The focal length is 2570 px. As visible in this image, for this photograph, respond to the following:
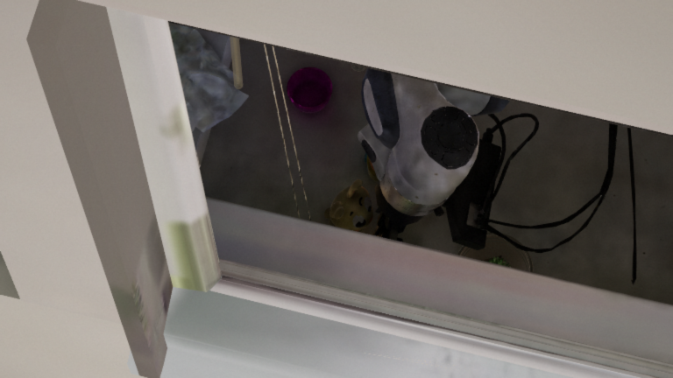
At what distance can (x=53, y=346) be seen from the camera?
10.272 ft

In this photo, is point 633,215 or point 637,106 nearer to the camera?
point 637,106

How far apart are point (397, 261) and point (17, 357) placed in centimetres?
55.0

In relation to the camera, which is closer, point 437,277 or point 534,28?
point 534,28

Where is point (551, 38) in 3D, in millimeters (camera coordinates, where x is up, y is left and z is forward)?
(114, -162, 1935)

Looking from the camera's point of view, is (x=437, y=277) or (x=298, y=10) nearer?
(x=298, y=10)

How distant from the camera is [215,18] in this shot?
2065mm

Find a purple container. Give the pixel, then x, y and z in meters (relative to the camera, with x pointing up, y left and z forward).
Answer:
(304, 82), at (0.139, 0.042, 3.356)

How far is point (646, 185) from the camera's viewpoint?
3298mm

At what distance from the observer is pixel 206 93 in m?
3.121

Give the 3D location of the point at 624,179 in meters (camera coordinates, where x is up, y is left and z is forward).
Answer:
(0.012, -0.371, 3.302)

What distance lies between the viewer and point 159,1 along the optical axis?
2.061m

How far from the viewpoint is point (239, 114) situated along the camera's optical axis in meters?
3.348

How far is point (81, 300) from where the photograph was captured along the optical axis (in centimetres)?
291.0

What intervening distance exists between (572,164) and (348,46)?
1299 mm

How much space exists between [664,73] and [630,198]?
53.50 inches

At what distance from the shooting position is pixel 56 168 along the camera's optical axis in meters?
2.525

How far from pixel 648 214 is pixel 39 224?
92.2cm
